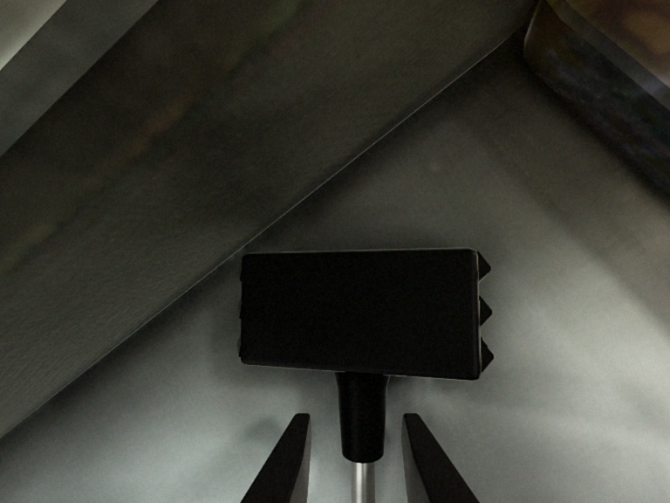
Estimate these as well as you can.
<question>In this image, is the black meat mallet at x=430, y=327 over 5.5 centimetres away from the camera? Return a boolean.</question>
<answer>true</answer>
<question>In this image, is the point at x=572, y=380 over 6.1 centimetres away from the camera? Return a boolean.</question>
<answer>true</answer>
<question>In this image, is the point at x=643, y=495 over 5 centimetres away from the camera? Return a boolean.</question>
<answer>true</answer>
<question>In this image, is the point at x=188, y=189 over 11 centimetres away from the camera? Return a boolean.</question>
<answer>false</answer>
